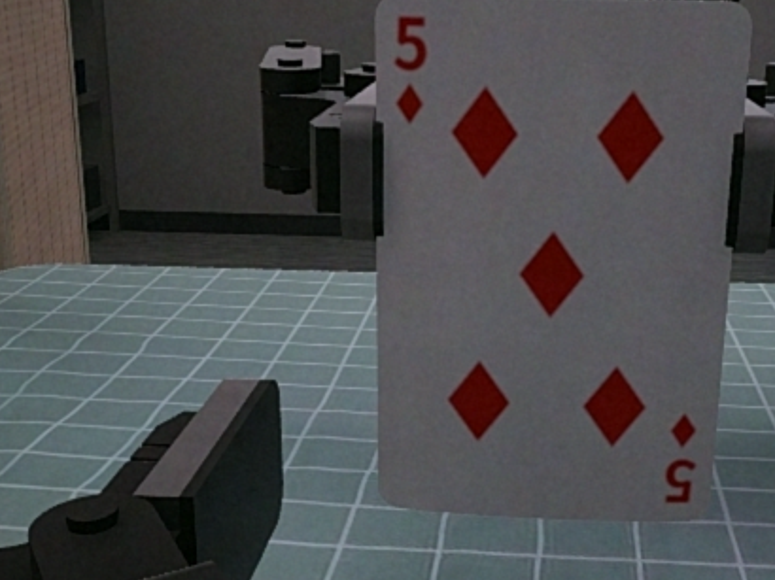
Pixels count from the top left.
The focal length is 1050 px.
### Left or right: where is the spot at pixel (x=456, y=388) relative to the jaws?
The answer is left.

### the playing card less than 2 inches from the end effector fingertips
Yep

### which direction should the robot hand go, and how much, to face the spot at pixel (x=707, y=335) straight on
A rough figure will do.
Jog 1 inch to the right and 0 inches up.

### What depth does the camera see the spot at pixel (x=707, y=335) at? A rough figure will do.
It's about 7 inches away.

